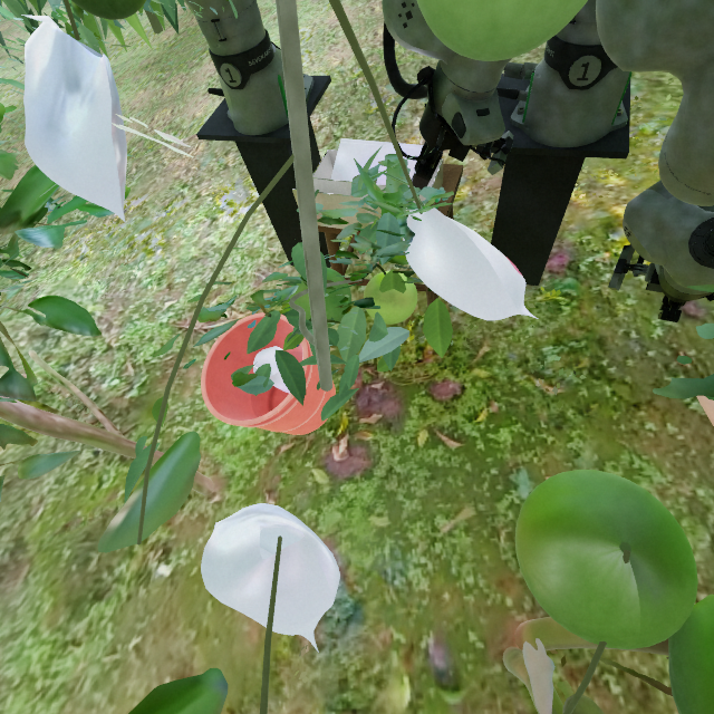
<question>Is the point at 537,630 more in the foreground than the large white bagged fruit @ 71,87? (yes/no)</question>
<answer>no</answer>
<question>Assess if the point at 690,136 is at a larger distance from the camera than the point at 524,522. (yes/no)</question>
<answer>yes</answer>
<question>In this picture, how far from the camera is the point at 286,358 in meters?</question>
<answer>0.395</answer>
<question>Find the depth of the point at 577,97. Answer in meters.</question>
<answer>0.607</answer>
